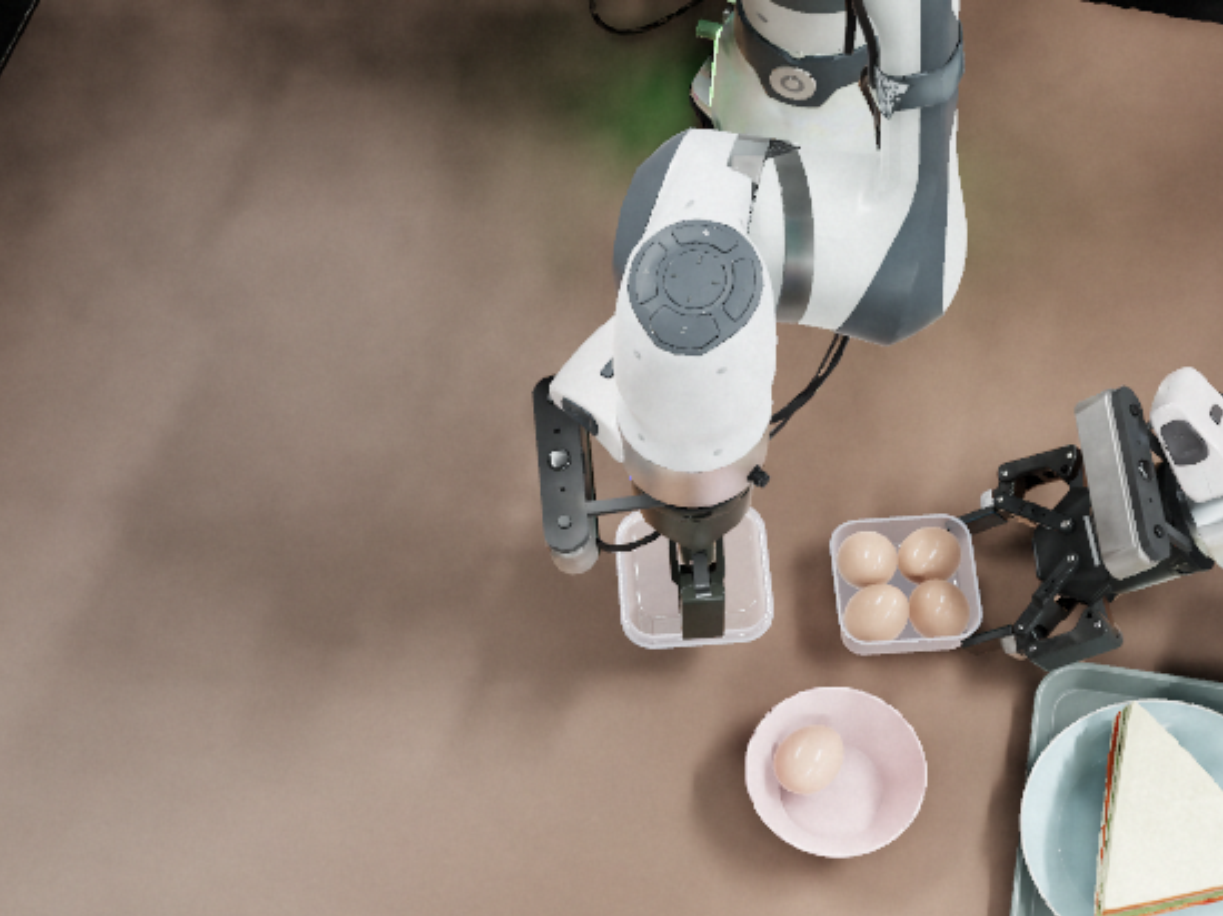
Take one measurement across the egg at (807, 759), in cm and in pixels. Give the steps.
Physical span ≈ 5.1 cm
Endpoints: (782, 785), (835, 732)
Span in the image = √((835 - 782)² + (785 - 732)²) = 75 px
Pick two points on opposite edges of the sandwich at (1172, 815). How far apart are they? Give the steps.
Physical span ≈ 12.6 cm
Endpoints: (1148, 713), (1194, 906)
Span in the image = √((1194 - 1148)² + (906 - 713)²) = 198 px
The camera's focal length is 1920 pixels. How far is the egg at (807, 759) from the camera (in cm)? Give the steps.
Distance from the camera = focal length × physical span / span in the image = 1920 × 5.1 / 75 = 130.6 cm
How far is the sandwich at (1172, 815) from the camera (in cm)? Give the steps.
Distance from the camera = focal length × physical span / span in the image = 1920 × 12.6 / 198 = 122.2 cm
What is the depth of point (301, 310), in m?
1.506
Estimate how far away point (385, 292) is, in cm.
150.4
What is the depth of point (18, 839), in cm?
136.5
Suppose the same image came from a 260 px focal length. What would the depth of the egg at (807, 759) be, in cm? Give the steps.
Distance from the camera = focal length × physical span / span in the image = 260 × 5.1 / 75 = 17.7 cm
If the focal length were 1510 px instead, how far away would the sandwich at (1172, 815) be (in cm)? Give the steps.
Distance from the camera = focal length × physical span / span in the image = 1510 × 12.6 / 198 = 96.1 cm
